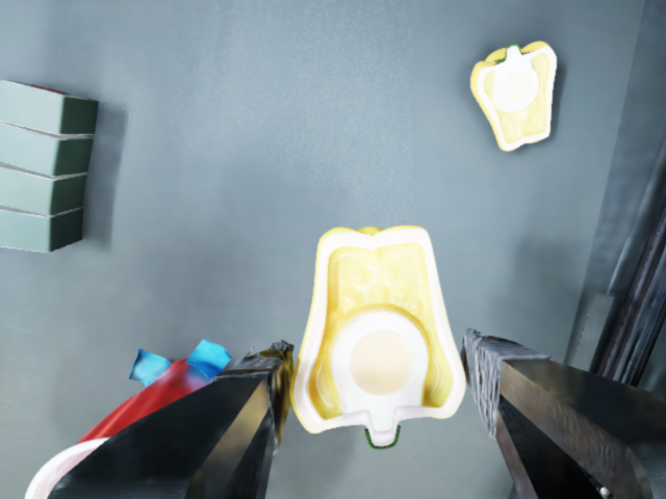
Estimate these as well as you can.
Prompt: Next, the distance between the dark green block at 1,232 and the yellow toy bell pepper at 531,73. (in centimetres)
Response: around 31.6 cm

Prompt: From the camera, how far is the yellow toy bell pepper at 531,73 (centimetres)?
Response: around 27.2 cm

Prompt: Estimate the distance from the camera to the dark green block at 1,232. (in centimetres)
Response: around 28.4 cm

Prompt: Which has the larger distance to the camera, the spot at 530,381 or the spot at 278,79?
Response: the spot at 278,79

